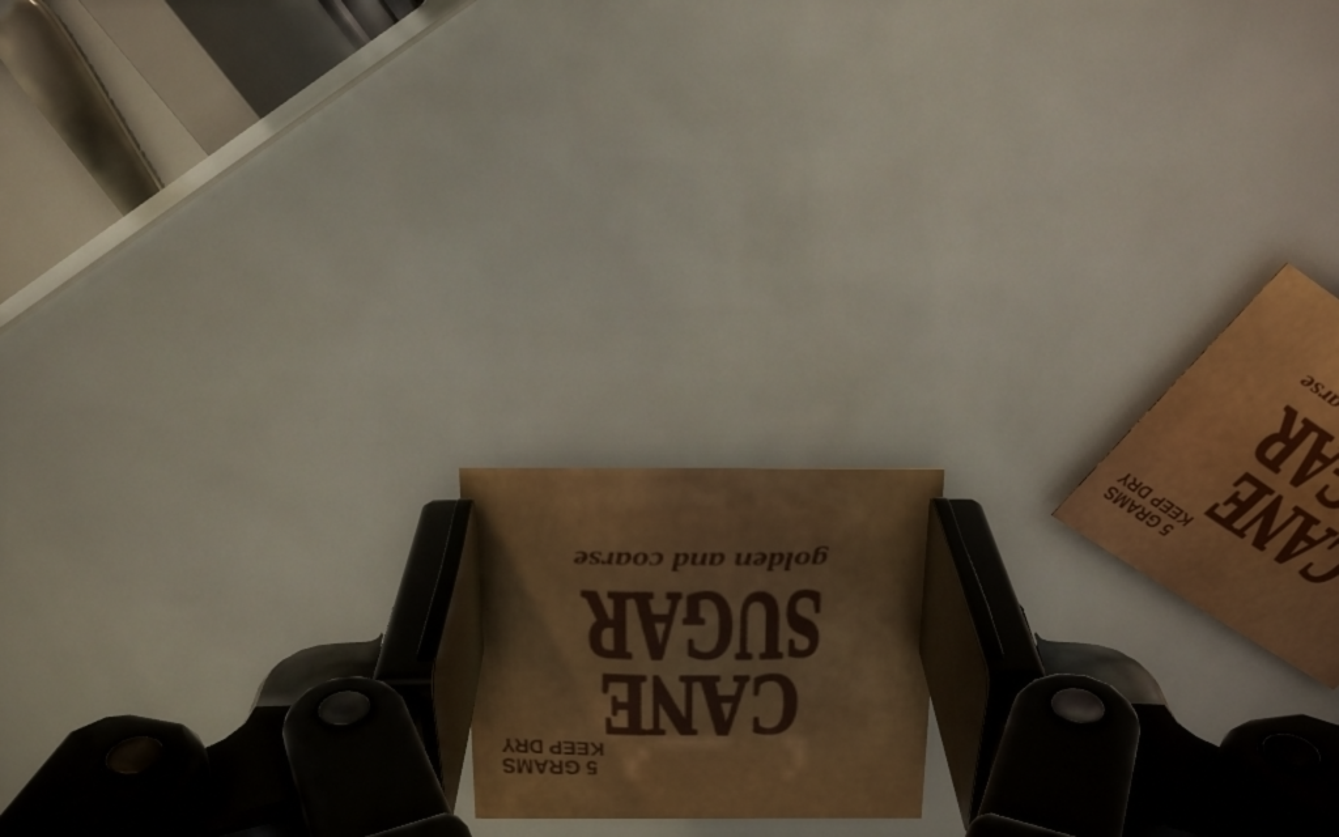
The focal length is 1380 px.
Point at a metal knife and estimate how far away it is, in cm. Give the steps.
Position in the image: (22, 34)
Endpoints: (46, 118), (99, 84)
Size in pixels = √((99 − 46)² + (118 − 84)²) = 63 px
Real size ≈ 1.6 cm
Distance from the camera = focal length × real size / size in pixels = 1380 × 1.6 / 63 = 35.0 cm
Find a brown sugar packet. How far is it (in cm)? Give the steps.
Position in the image: (808, 574)
Endpoints: (483, 643), (919, 643)
Size in pixels = 919 − 483 = 436 px
Real size ≈ 5.6 cm
Distance from the camera = focal length × real size / size in pixels = 1380 × 5.6 / 436 = 17.7 cm
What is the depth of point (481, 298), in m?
0.201
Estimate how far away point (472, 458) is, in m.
0.214
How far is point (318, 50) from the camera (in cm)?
29.9
